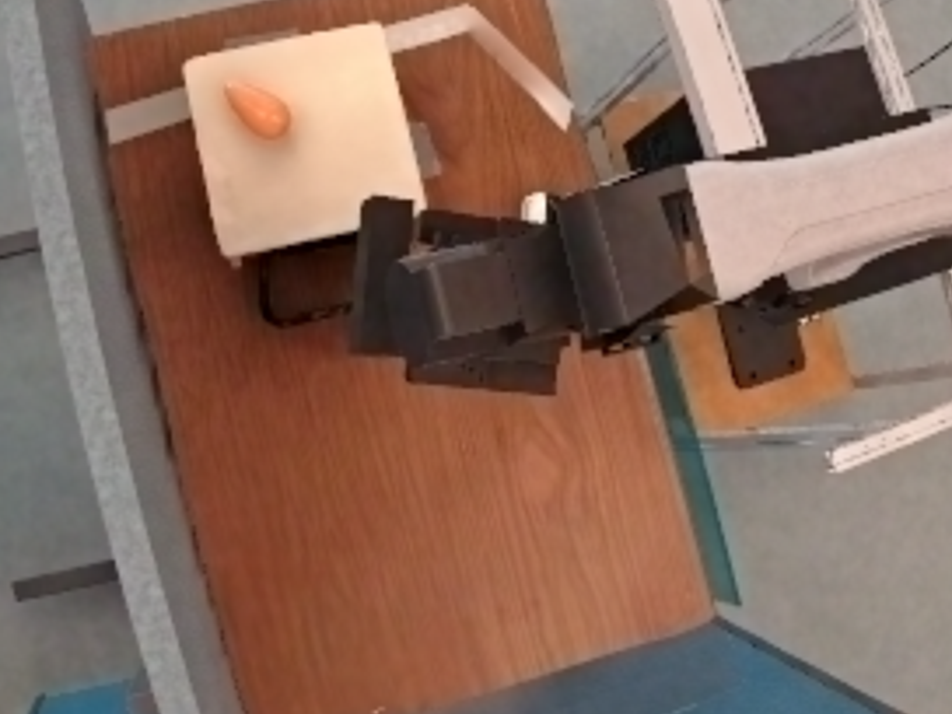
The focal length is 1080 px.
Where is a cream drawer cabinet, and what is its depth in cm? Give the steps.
Location: (299, 173)
Opposite edges: (203, 165), (405, 115)
Apparent span = sqrt((405 - 203)**2 + (165 - 115)**2) = 208 px
Physical span ~ 15.1 cm
Depth = focal length * physical span / apparent span = 1080 * 15.1 / 208 = 78.4 cm
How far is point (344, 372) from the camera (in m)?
0.842
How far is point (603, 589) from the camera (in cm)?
84.3
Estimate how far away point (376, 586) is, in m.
0.812
